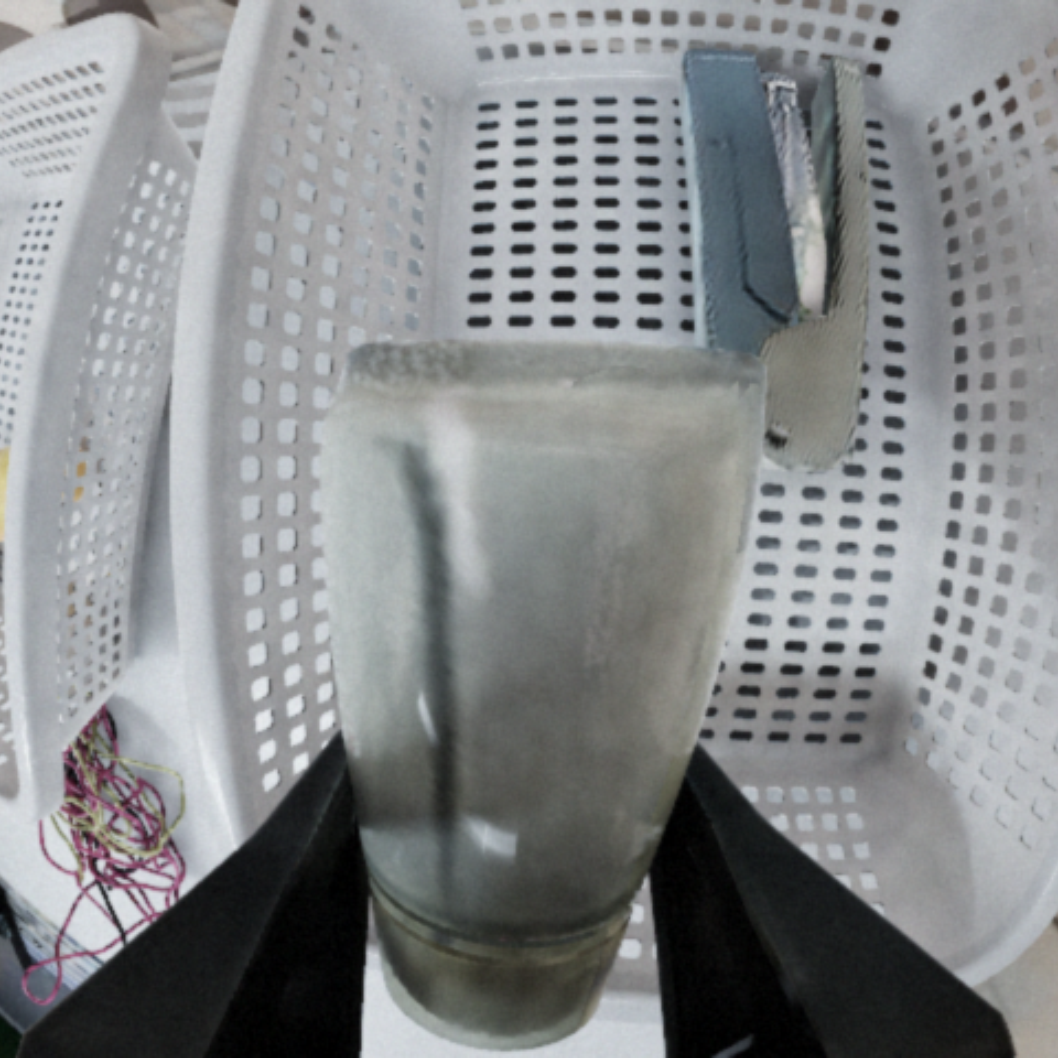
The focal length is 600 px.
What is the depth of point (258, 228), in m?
0.14
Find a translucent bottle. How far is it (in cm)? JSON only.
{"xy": [470, 530], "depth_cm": 6.1}
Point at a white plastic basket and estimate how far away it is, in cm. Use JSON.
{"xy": [973, 880], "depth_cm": 12.6}
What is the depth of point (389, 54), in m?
0.17
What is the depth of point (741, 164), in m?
0.15
